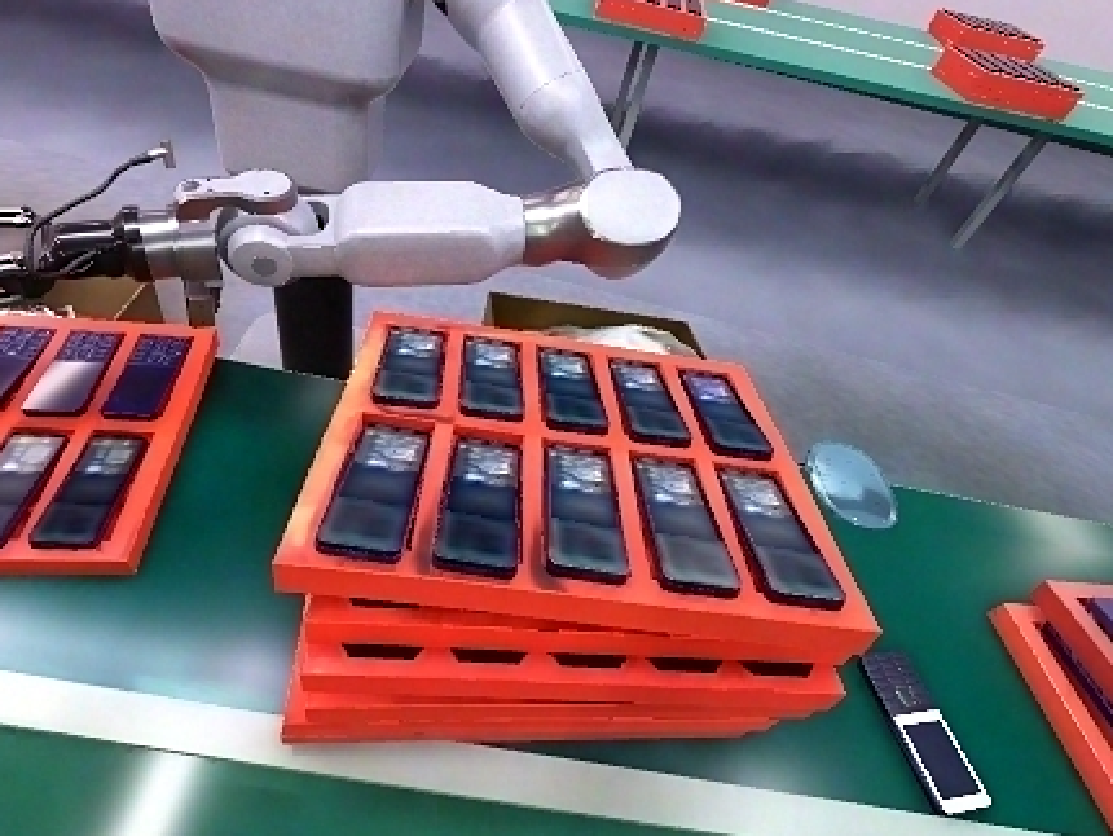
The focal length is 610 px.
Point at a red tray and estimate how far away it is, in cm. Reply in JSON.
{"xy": [296, 544], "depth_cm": 37.0}
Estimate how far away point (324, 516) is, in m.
0.38
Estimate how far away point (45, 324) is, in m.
0.69
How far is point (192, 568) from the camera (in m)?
0.55
